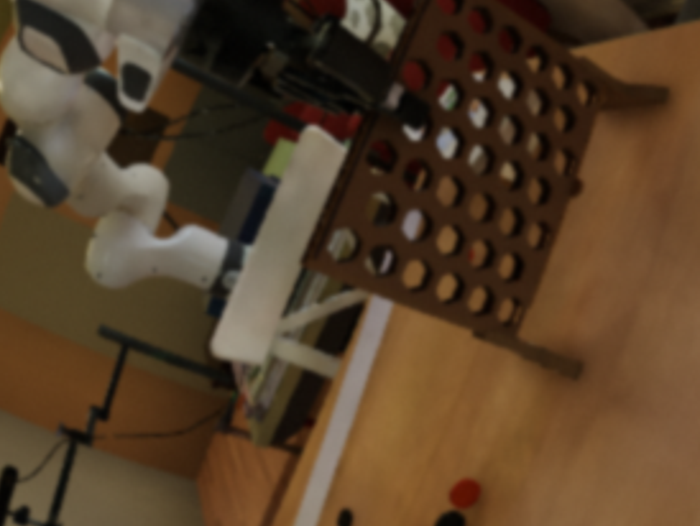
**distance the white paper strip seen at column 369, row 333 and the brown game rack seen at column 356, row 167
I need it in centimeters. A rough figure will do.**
around 47cm

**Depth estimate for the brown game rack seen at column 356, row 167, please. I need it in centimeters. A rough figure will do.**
around 40cm

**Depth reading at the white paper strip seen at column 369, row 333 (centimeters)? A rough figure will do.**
around 84cm

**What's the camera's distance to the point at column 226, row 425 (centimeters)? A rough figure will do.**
around 117cm

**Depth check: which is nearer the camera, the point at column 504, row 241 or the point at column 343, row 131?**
the point at column 504, row 241

